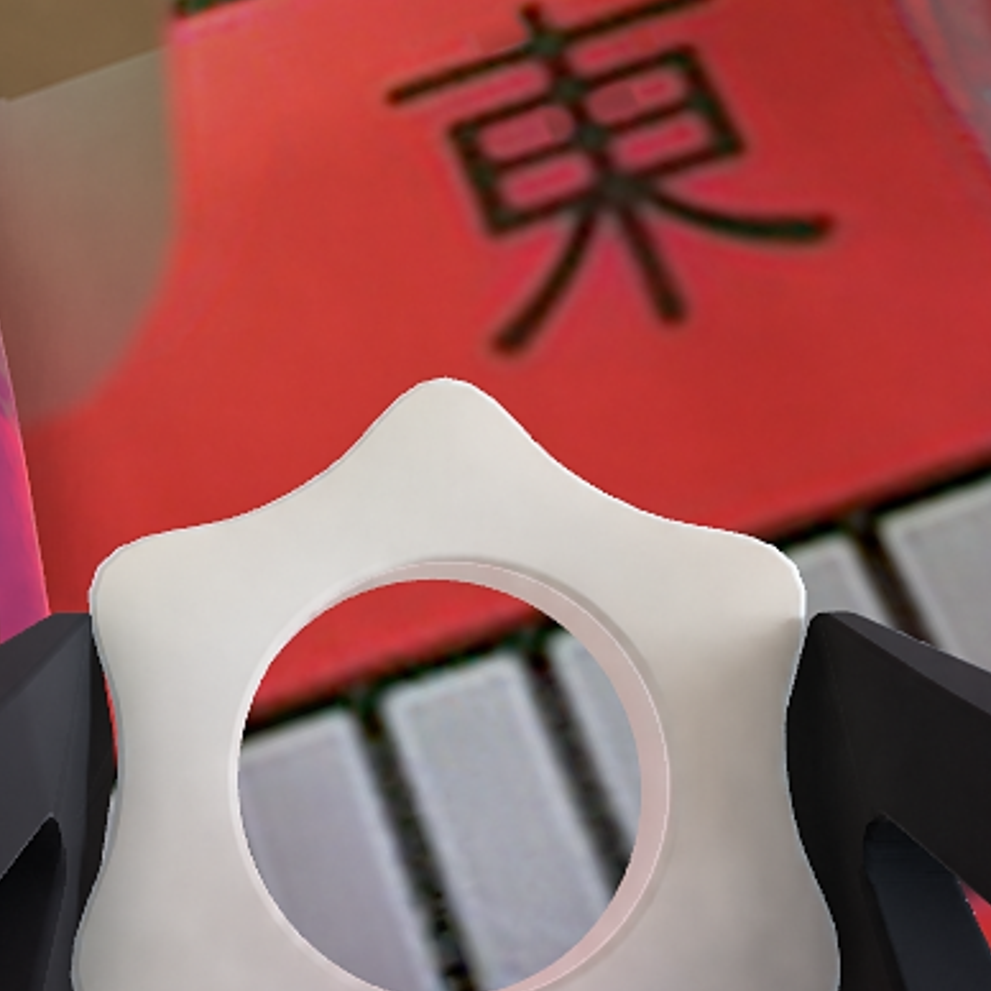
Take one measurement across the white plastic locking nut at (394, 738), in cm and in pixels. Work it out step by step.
True span ≈ 4.6 cm
Edges: (117, 738), (786, 738)
Apparent span = 786 - 117 = 669 px
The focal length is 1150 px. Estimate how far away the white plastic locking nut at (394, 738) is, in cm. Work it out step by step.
Distance = focal length · true span / apparent span = 1150 · 4.6 / 669 = 7.9 cm
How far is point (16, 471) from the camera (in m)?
0.148
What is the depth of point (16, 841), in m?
0.064
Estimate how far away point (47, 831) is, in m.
0.072
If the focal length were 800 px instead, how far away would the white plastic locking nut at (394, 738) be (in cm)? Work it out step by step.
Distance = focal length · true span / apparent span = 800 · 4.6 / 669 = 5.5 cm
